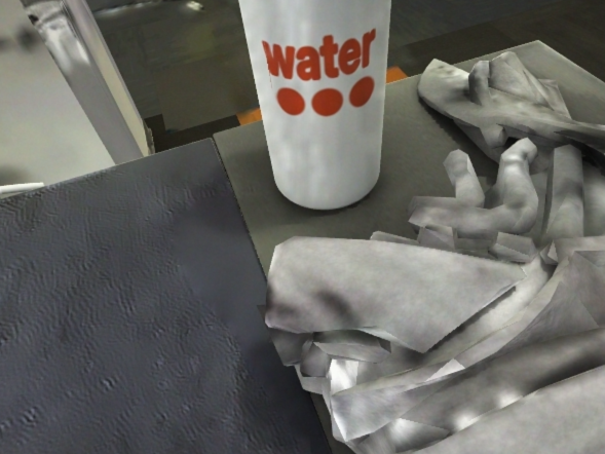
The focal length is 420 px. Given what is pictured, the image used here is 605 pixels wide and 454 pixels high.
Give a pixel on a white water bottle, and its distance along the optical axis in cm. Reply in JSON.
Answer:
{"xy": [339, 43], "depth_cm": 23.1}

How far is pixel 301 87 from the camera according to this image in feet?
0.83

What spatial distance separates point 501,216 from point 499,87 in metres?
0.24

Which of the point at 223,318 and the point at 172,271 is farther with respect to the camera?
the point at 172,271

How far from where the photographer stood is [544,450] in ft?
0.45

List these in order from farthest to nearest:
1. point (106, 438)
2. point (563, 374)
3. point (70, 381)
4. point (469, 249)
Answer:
point (70, 381), point (106, 438), point (469, 249), point (563, 374)

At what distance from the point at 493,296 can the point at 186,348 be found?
0.20 m

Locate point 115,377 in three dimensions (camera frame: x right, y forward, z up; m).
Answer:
(-0.122, 0.273, -0.098)

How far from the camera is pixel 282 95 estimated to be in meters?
0.26

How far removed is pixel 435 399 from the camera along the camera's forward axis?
0.16 m

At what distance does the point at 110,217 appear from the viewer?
1.198 feet

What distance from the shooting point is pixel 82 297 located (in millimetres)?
315

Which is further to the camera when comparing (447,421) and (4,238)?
(4,238)

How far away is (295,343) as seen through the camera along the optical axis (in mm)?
202

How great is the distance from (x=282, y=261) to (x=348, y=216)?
0.470 ft

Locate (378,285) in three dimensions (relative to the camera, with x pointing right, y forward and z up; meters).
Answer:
(0.032, 0.177, -0.024)

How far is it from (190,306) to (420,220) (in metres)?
0.18

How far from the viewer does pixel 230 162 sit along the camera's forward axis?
0.39 m
